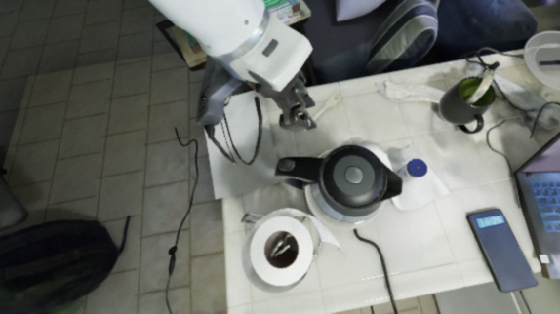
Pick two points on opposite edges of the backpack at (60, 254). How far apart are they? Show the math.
Physical size ~ 43.0 cm
Edge pixels: (58, 220), (63, 305)
Size in the image = sqrt((63 - 58)**2 + (305 - 220)**2) = 85 px
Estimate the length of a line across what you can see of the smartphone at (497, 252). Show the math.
Physical size ~ 8.5 cm
Edge pixels: (484, 259), (517, 242)
Size in the image = sqrt((517 - 484)**2 + (259 - 242)**2) = 37 px
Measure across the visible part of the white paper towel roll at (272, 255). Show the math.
Physical size ~ 11.5 cm
Edge pixels: (246, 276), (318, 220)
Size in the image = sqrt((318 - 246)**2 + (276 - 220)**2) = 91 px
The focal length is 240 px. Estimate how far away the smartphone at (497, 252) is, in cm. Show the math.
Distance from the camera = focal length * physical size / size in the image = 240 * 8.5 / 37 = 55.1 cm
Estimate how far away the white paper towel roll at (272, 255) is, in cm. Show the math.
Distance from the camera = focal length * physical size / size in the image = 240 * 11.5 / 91 = 30.3 cm
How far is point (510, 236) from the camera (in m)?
0.532
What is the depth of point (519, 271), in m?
0.505
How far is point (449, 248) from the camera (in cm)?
54.4
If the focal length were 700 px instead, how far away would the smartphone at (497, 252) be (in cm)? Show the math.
Distance from the camera = focal length * physical size / size in the image = 700 * 8.5 / 37 = 160.8 cm
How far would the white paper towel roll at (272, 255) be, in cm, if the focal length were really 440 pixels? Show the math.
Distance from the camera = focal length * physical size / size in the image = 440 * 11.5 / 91 = 55.6 cm
